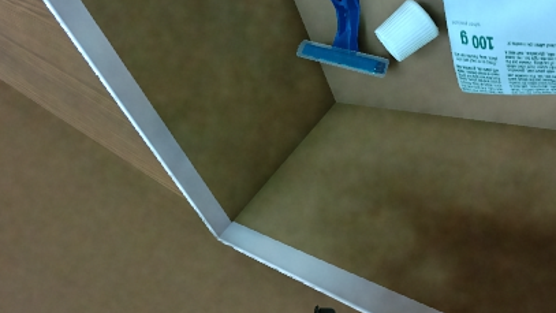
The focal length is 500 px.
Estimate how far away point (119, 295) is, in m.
0.56
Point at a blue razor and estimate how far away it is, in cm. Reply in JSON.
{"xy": [347, 55], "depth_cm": 21.5}
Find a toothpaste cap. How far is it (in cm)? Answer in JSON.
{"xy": [418, 25], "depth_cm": 18.4}
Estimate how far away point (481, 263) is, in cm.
17.0
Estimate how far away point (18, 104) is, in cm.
78.2
